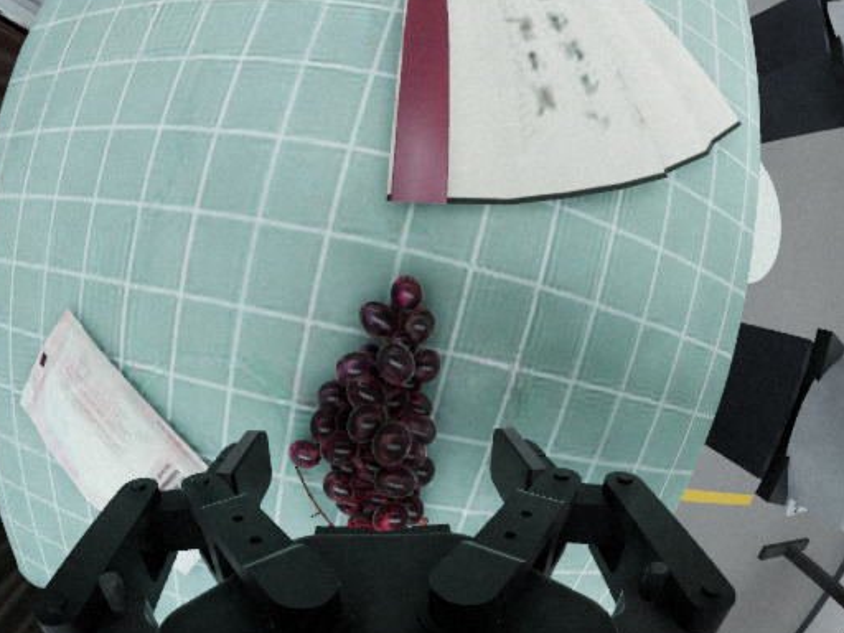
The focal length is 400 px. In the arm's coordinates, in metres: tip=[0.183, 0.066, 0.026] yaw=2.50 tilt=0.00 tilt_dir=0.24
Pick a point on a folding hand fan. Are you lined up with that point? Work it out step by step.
Folding hand fan: pixel (534, 22)
Where the gripper would land: (380, 420)
Offset right in the image ≈ 0.082 m
Offset up in the image ≈ 0.210 m
Image right, in the arm's axes = (cos(yaw), sin(yaw)) = (cos(2.50), sin(2.50)) = (-0.801, 0.598)
Image up, in the arm's axes = (-sin(yaw), cos(yaw)) = (-0.598, -0.801)
Move = offset right · image right + offset up · image up = 0.082 · (-0.801, 0.598) + 0.210 · (-0.598, -0.801) = (-0.191, -0.119) m
New position = tip + move = (0.183, 0.066) + (-0.191, -0.119) = (-0.008, -0.053) m
Length of the move = √((-0.191)² + (-0.119)²) = 0.225 m
Lined up (within 0.02 m)? 0.225 ≥ 0.02, so no
